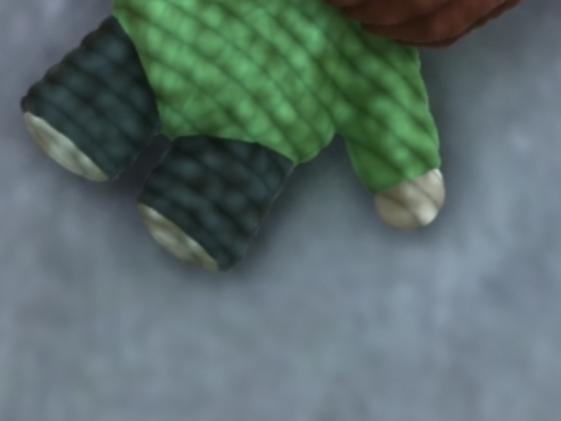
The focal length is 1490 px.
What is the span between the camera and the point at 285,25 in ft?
0.727

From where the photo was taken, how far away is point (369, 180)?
235 mm

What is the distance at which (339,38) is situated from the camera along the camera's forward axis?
0.740 ft

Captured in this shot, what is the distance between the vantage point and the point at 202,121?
22.7 centimetres

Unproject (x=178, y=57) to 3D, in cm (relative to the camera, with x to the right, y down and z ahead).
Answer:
(-1.5, -2.3, 22.2)

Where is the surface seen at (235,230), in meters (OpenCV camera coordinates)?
(-0.007, 0.003, 0.230)

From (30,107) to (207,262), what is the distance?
0.036m

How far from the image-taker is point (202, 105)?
0.225m

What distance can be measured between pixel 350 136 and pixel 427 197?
15 mm

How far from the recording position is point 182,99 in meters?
0.226

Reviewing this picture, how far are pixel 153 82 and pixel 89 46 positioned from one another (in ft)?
0.039

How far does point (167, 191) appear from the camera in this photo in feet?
0.752

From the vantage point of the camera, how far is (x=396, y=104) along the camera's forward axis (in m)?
0.229
